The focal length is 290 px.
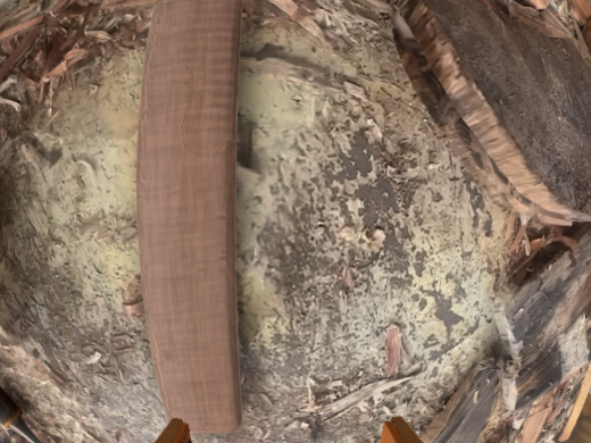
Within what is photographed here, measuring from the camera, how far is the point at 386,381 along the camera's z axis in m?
0.17

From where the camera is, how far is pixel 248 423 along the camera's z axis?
0.16m

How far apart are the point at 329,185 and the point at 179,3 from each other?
12.9 cm

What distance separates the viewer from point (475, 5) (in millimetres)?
105

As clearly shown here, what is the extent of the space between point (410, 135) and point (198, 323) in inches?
6.21

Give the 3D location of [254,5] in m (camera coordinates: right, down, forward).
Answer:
(-0.022, -0.128, 0.134)

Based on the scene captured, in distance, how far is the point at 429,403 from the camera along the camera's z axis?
0.604 feet

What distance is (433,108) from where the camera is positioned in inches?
6.00

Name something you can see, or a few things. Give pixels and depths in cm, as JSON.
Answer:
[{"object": "wood shavings", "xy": [17, 60], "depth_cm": 10.1}, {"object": "dark wood slab", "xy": [490, 83], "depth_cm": 10.7}, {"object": "brown wood strip", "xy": [202, 93], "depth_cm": 11.9}, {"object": "dark grey wood offcut", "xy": [463, 424], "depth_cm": 17.3}]

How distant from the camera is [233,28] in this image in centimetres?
11.8

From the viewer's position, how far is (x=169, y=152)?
0.391 ft

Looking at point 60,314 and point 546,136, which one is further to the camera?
point 60,314

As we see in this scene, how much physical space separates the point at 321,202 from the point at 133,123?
0.11 meters

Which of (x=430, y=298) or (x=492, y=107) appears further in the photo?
(x=430, y=298)

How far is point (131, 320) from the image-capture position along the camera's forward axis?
139 millimetres

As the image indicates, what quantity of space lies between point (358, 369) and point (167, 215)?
0.15m

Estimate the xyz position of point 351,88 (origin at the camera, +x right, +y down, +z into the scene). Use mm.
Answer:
(32, -75, 148)

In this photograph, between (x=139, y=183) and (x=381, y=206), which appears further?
(x=381, y=206)
